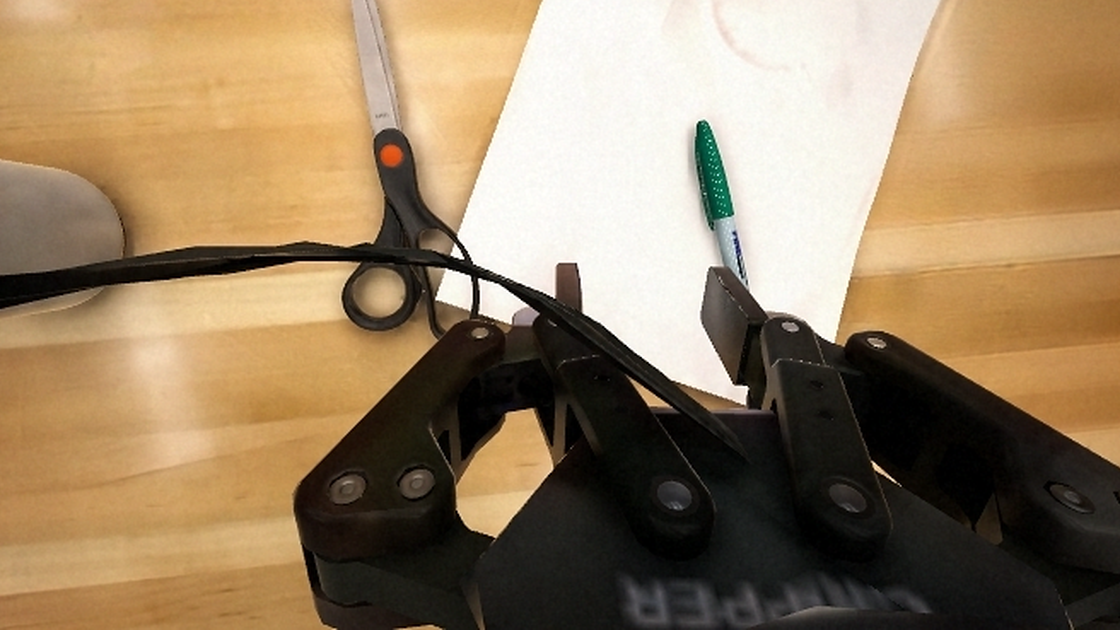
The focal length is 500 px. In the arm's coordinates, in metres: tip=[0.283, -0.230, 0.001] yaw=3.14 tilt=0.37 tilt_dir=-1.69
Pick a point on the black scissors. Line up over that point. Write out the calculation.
Black scissors: at (396, 156)
Going straight down, the gripper lands at: (596, 267)
Error right in the picture: about -0.104 m
Error up in the picture: about 0.054 m
Picture right, in the arm's axes = (cos(yaw), sin(yaw)) = (cos(3.14), sin(3.14)) = (-1.000, 0.002)
Picture up, in the arm's axes = (-sin(yaw), cos(yaw)) = (-0.002, -1.000)
Move = error right * picture right + error up * picture up = -0.104 * (-1.000, 0.002) + 0.054 * (-0.002, -1.000) = (0.104, -0.054) m
Target = tip + move = (0.283, -0.230) + (0.104, -0.054) = (0.387, -0.284) m
Length of the move = sqrt(0.104^2 + (-0.054)^2) = 0.117 m
Already lined up (within 0.02 m)? 0.117 >= 0.02, so no
